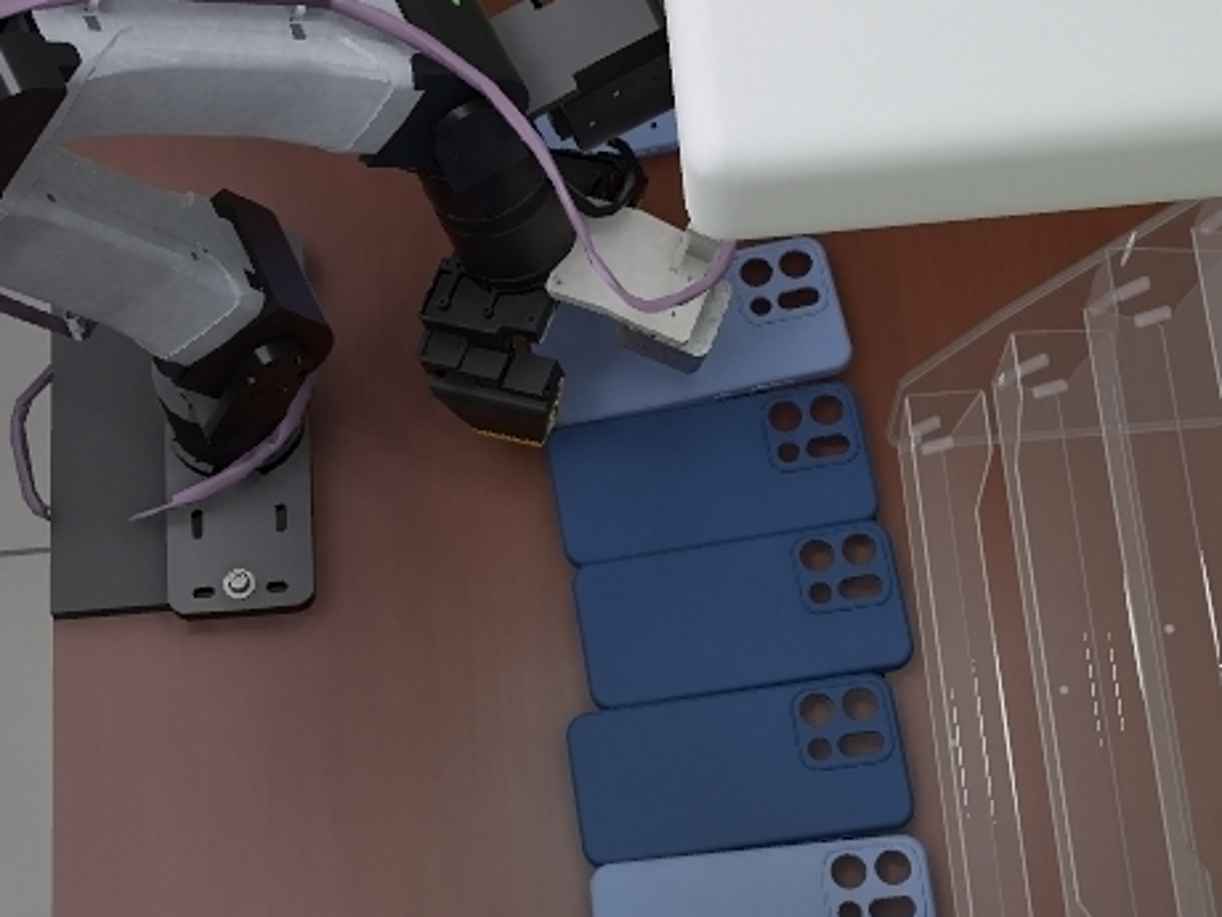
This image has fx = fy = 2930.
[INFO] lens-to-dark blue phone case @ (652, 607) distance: 1.36 m
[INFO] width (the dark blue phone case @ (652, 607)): 0.07 m
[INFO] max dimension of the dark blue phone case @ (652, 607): 0.15 m
